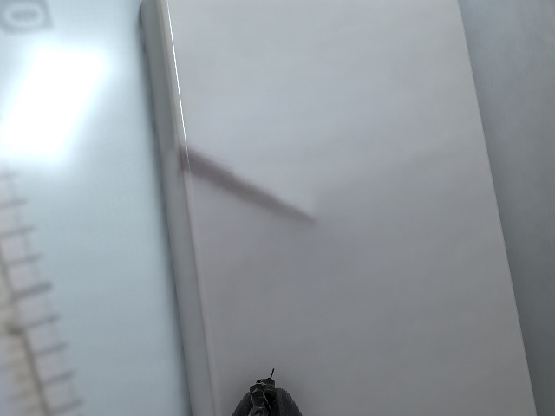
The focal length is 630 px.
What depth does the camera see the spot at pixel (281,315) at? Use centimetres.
10.9cm
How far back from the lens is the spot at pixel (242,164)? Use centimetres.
11.0cm
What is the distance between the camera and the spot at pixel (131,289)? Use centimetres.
11.2cm
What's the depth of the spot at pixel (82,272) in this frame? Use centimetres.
10.8cm
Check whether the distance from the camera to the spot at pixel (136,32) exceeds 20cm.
no
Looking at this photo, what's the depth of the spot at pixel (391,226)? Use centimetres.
12.2cm
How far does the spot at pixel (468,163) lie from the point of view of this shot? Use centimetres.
13.4cm
